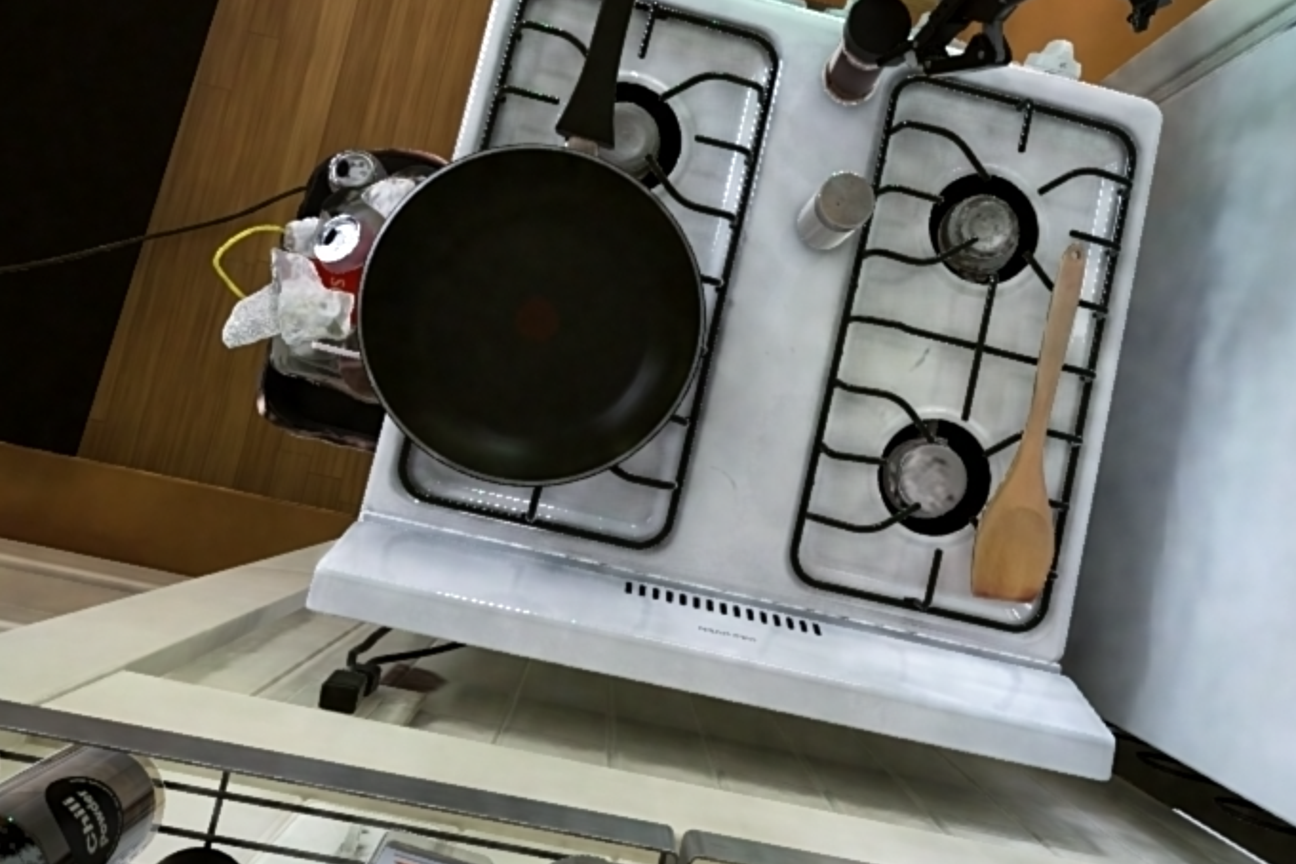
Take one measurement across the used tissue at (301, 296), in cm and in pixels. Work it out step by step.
Physical span ~ 10.9 cm
Endpoints: (243, 299), (353, 295)
Apparent span = sqrt((353 - 243)**2 + (299 - 295)**2) = 110 px
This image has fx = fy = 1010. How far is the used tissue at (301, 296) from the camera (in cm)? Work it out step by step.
Distance = focal length * physical span / apparent span = 1010 * 10.9 / 110 = 100.1 cm
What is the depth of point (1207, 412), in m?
0.882
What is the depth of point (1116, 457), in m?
1.020
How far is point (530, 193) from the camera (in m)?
0.817
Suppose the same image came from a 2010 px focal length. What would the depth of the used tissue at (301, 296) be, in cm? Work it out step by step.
Distance = focal length * physical span / apparent span = 2010 * 10.9 / 110 = 199.2 cm
